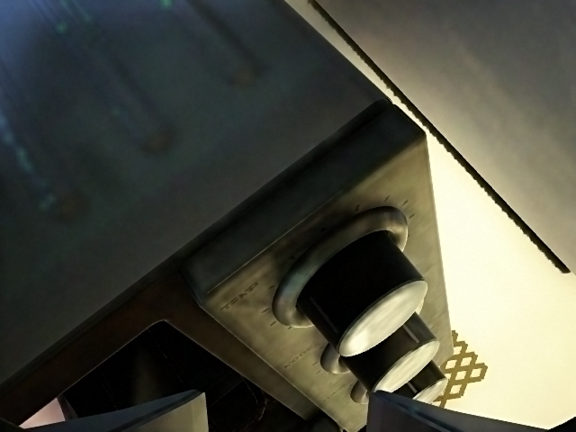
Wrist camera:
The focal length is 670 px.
| remaining stroke from the gripper tips to point column 571, row 8 | 130 millimeters |
| claw tip to point column 184, row 238 distance | 50 millimeters |
| forward gripper travel left to point column 2, row 19 | 120 millimeters |
| lateral correction for point column 2, row 19 | left: 89 millimeters |
| left/right shift for point column 571, row 8 | right: 92 millimeters |
